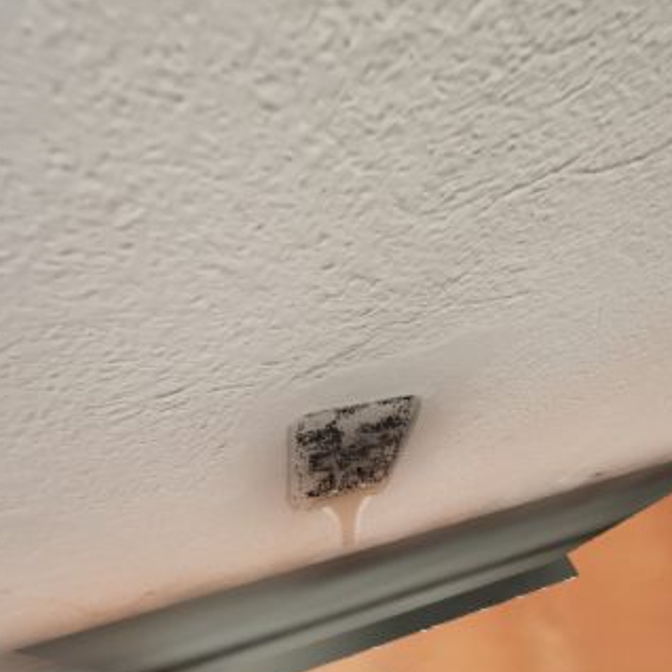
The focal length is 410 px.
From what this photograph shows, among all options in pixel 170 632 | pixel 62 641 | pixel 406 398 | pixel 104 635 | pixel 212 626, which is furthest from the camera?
pixel 212 626

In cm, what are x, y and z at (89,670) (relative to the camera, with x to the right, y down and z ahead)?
(-30.1, 42.6, 44.6)

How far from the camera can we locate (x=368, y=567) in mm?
463

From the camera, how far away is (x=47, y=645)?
33.4 cm

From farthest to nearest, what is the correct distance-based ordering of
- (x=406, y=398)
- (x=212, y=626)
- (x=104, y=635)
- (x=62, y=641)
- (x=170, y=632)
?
(x=212, y=626)
(x=170, y=632)
(x=104, y=635)
(x=62, y=641)
(x=406, y=398)

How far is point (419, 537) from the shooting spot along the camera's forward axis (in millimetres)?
429

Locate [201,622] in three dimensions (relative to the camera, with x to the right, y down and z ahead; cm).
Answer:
(-15.4, 34.7, 42.8)

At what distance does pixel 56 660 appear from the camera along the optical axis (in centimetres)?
37.4

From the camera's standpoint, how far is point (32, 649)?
33.1 cm

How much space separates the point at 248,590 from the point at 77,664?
22.6 centimetres

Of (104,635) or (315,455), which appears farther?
(104,635)

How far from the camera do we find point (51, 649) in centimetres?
34.6

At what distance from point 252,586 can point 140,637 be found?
14.9 cm

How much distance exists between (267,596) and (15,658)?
23.4cm

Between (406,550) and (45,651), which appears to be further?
(406,550)

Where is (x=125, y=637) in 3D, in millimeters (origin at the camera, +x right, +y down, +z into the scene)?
(-218, 328, 385)

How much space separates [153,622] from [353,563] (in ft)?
0.706

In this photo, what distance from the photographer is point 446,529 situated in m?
0.436

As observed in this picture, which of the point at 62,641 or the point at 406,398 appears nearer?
the point at 406,398

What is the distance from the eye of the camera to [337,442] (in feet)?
0.740

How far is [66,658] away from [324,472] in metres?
0.395

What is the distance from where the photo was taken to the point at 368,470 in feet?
0.864

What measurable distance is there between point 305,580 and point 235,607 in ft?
0.286
